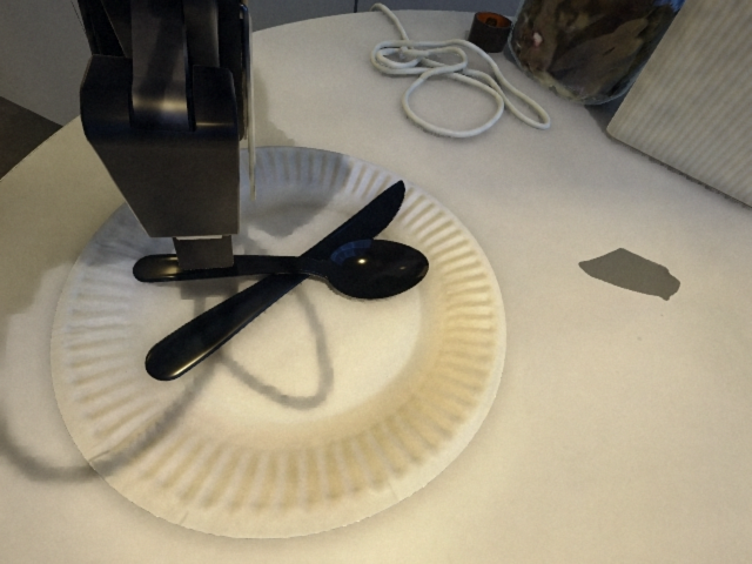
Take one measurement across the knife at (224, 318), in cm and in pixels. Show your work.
True size ≈ 1.8 cm
Edges: (216, 305), (236, 334)
Apparent size = √((236 - 216)² + (334 - 305)²) = 35 px
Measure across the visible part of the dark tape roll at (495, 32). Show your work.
True size ≈ 4.2 cm
Edges: (471, 26), (507, 37)
Apparent size = √((507 - 471)² + (37 - 26)²) = 38 px
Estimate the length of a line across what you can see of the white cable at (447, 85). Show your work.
True size ≈ 18.4 cm
Edges: (371, 52), (547, 128)
Apparent size = √((547 - 371)² + (128 - 52)²) = 192 px
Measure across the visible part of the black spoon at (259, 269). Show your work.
True size ≈ 15.9 cm
Edges: (133, 269), (428, 269)
Apparent size = 428 - 133 = 295 px
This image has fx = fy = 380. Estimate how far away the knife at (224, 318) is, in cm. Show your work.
Distance from the camera = focal length × true size / apparent size = 380 × 1.8 / 35 = 19.5 cm
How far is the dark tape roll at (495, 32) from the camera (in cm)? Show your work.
Distance from the camera = focal length × true size / apparent size = 380 × 4.2 / 38 = 42.0 cm
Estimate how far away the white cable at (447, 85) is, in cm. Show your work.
Distance from the camera = focal length × true size / apparent size = 380 × 18.4 / 192 = 36.4 cm
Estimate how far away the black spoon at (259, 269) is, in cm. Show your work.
Distance from the camera = focal length × true size / apparent size = 380 × 15.9 / 295 = 20.5 cm
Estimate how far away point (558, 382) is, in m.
0.208
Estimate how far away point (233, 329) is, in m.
0.191
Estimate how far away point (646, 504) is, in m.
0.178
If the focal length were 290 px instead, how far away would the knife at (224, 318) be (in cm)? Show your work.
Distance from the camera = focal length × true size / apparent size = 290 × 1.8 / 35 = 14.9 cm
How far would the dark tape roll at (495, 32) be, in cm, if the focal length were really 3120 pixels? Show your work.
Distance from the camera = focal length × true size / apparent size = 3120 × 4.2 / 38 = 344.8 cm
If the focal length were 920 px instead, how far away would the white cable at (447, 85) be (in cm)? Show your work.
Distance from the camera = focal length × true size / apparent size = 920 × 18.4 / 192 = 88.2 cm
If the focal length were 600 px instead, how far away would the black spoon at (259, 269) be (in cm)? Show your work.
Distance from the camera = focal length × true size / apparent size = 600 × 15.9 / 295 = 32.3 cm
